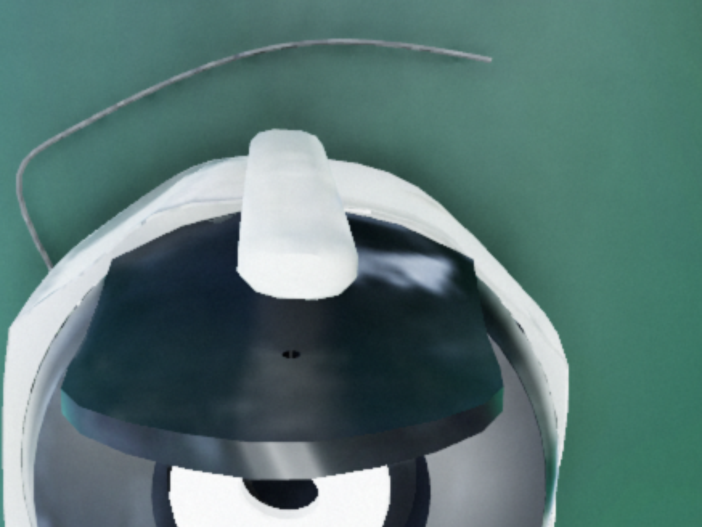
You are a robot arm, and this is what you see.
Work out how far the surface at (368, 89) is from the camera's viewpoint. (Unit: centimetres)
25.1 cm.

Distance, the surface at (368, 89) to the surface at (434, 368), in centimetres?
11.5 cm.

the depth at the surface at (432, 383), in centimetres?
14.7 cm.

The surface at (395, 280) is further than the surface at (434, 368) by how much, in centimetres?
2.9 cm.

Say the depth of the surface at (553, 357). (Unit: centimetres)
20.6 cm.

